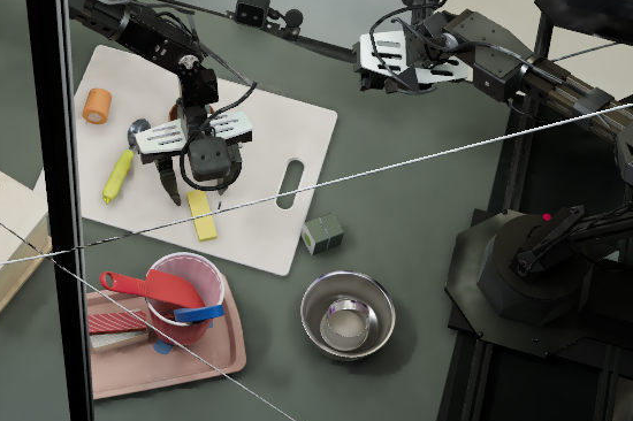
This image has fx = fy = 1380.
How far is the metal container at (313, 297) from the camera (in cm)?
186.5
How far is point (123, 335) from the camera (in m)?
1.748
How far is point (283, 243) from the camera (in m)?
1.855
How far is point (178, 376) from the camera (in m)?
1.742
